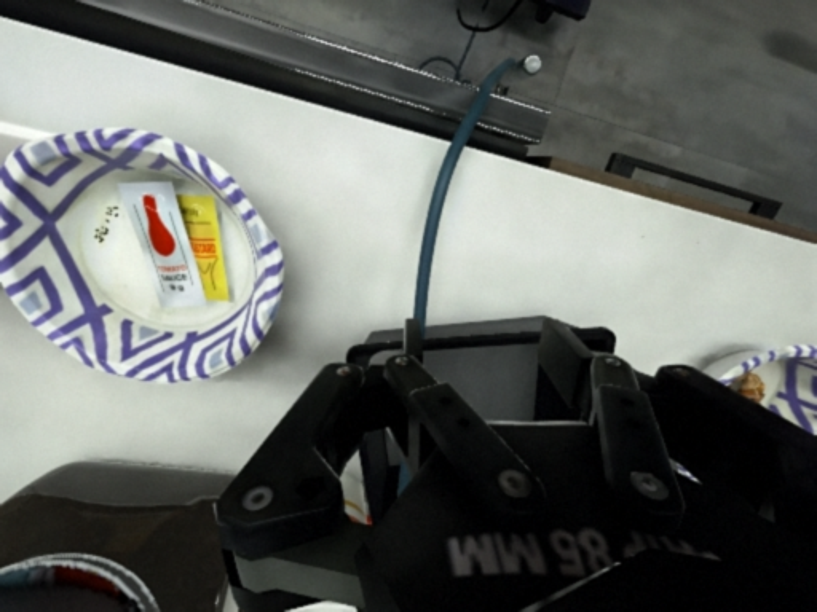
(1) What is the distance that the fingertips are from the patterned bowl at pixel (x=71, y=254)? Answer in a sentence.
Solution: From the end effector fingertips to the patterned bowl at pixel (x=71, y=254) it is 24.9 centimetres.
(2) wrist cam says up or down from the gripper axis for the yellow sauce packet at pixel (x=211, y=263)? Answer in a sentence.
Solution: In the wrist camera image, pointing straight at the yellow sauce packet at pixel (x=211, y=263) requires the gripper to move up.
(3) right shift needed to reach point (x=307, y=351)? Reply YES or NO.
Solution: NO
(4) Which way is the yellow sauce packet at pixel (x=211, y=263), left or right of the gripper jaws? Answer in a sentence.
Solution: To grasp the yellow sauce packet at pixel (x=211, y=263), the jaws have to slide left.
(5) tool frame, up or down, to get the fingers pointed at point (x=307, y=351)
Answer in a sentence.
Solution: In the gripper frame, the vertical direction toward point (x=307, y=351) is down.
